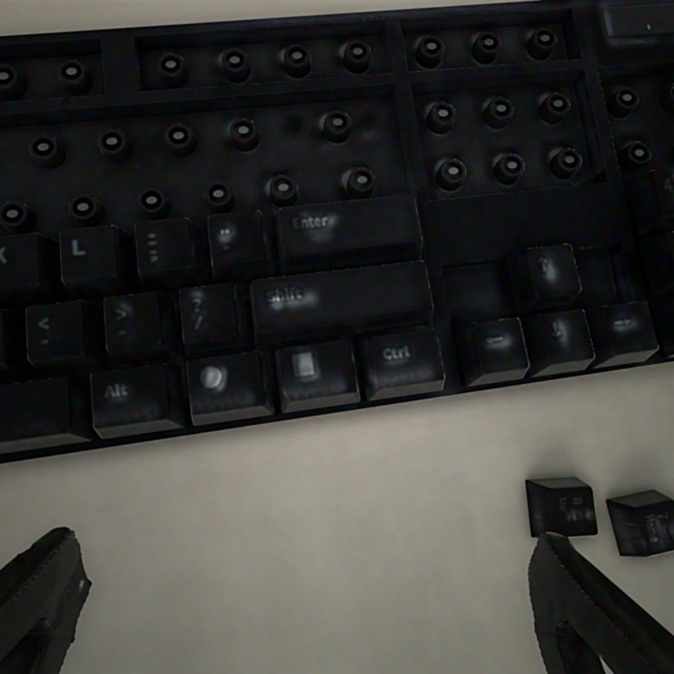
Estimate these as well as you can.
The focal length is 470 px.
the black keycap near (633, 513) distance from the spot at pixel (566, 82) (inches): 5.5
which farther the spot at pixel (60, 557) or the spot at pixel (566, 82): spot at pixel (566, 82)
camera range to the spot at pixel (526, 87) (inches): 6.2
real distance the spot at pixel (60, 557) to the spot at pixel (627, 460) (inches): 6.3
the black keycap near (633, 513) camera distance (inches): 5.5
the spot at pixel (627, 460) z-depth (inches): 6.0
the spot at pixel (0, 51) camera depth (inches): 5.5
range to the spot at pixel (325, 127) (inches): 5.7
